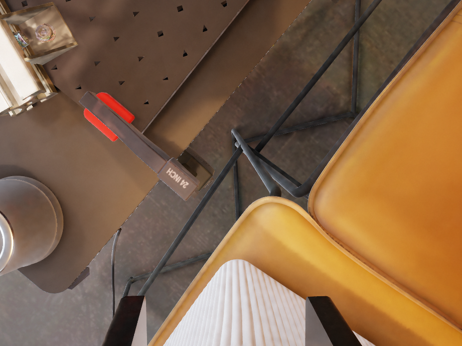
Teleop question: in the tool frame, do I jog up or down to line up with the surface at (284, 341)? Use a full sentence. For pointing at the surface at (284, 341), the required vertical shift in the tool frame is down.
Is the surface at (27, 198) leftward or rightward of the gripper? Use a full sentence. The surface at (27, 198) lies to the gripper's left.
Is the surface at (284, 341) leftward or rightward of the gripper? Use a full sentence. The surface at (284, 341) lies to the gripper's right.
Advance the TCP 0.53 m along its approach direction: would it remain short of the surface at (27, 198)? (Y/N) N
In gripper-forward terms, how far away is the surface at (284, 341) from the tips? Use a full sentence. In the gripper's forward direction, the gap from the tips to the surface at (284, 341) measures 12.4 cm.
